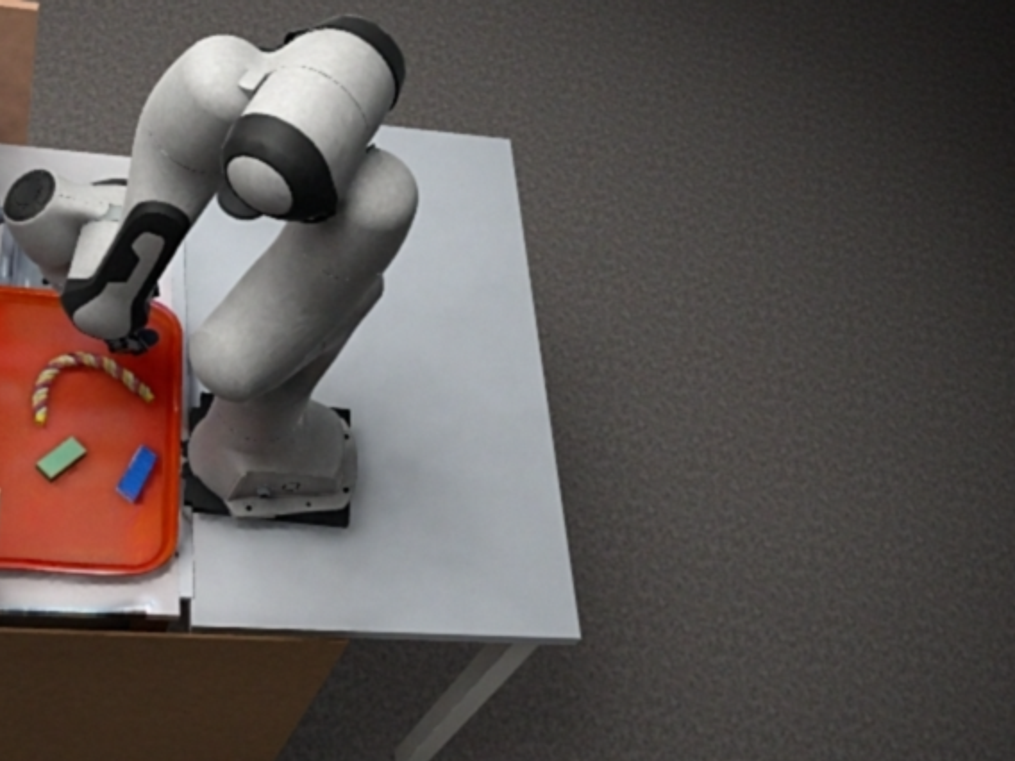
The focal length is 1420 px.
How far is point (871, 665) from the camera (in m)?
2.797
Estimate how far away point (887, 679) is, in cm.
278.9
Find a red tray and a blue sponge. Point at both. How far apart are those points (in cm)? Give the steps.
Red tray: pixel (0, 451), depth: about 180.9 cm
Blue sponge: pixel (131, 490), depth: about 180.5 cm
Gap in the image plane: about 17.4 cm
Depth gap = 180.9 - 180.5 = 0.4 cm
Straight-line distance = sqrt(gap in the image plane^2 + depth gap^2) = sqrt(17.4^2 + 0.4^2) = 17.4 cm
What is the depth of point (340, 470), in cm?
181.9
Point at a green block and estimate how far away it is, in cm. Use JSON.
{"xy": [70, 449], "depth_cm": 181.5}
